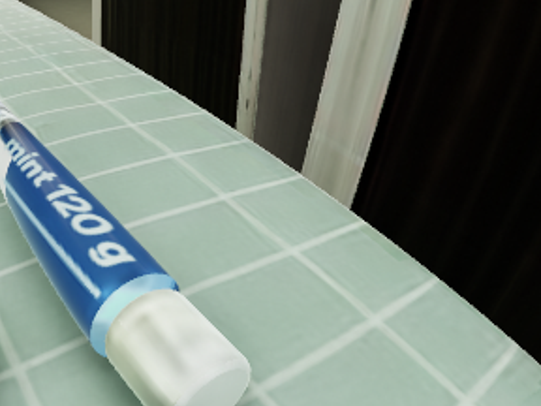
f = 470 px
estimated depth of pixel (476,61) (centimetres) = 35
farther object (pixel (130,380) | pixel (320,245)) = pixel (320,245)
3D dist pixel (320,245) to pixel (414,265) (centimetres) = 4
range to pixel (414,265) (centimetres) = 17
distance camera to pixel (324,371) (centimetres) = 12
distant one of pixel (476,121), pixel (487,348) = pixel (476,121)
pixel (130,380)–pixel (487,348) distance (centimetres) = 11
